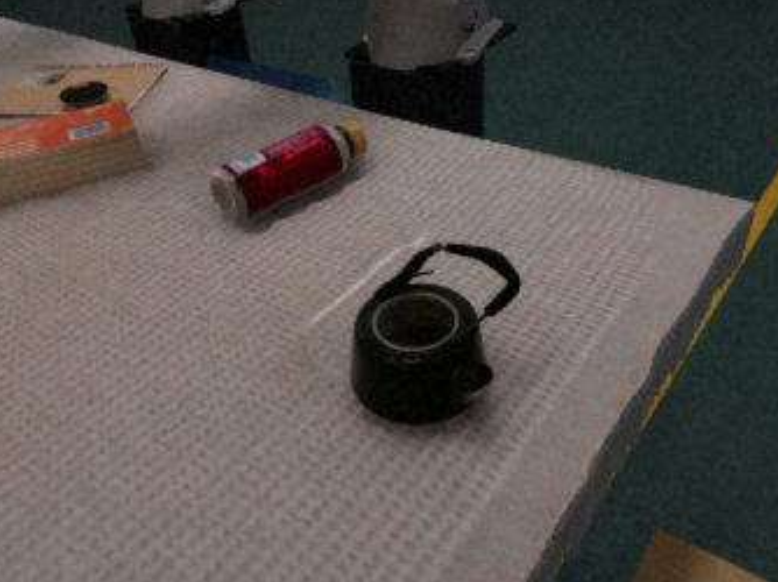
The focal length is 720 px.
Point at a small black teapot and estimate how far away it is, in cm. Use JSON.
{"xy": [425, 336], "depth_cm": 55.4}
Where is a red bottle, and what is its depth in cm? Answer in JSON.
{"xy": [327, 152], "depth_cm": 72.0}
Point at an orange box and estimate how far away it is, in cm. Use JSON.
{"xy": [12, 173], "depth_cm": 74.8}
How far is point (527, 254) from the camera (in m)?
0.634
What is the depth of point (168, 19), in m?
1.233
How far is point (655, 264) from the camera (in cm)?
61.1
